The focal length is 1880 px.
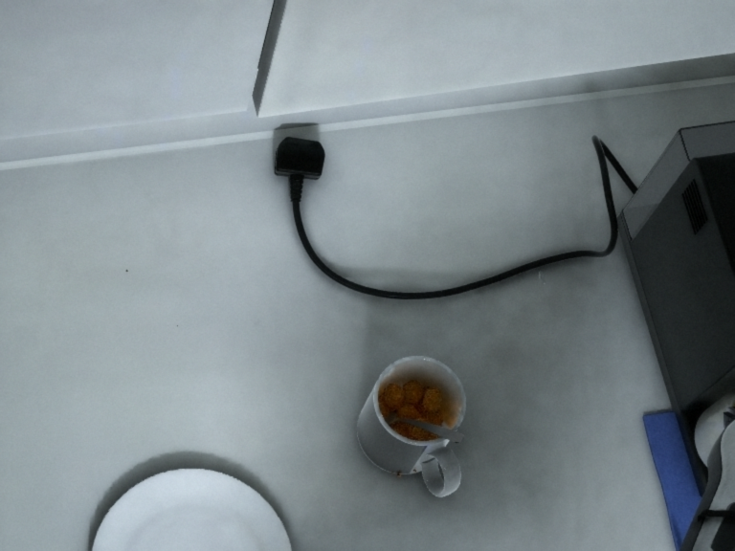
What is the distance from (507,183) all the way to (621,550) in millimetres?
403

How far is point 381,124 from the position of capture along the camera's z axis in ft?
6.485

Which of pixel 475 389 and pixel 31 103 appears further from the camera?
pixel 475 389

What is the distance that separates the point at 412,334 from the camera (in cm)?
189.2

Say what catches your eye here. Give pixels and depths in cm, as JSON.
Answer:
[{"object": "spoon", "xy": [443, 431], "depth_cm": 174.9}, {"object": "blue cloth", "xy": [673, 467], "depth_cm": 187.9}]

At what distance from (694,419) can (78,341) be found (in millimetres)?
619

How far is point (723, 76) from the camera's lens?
2.063 meters

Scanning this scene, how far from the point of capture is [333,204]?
1.932 metres

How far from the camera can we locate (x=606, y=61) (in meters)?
1.280

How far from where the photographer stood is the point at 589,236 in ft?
6.456

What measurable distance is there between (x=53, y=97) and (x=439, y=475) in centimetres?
77.3

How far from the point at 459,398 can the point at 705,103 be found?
1.641 feet

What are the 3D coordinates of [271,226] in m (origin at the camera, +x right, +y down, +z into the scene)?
(-0.098, -0.050, 1.911)

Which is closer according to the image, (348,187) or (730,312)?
(730,312)

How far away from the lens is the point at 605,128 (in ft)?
6.630

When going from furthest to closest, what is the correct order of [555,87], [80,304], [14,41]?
[555,87], [80,304], [14,41]

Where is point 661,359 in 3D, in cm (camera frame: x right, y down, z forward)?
(29.9, 8.5, 191.3)

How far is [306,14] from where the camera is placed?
111.9cm
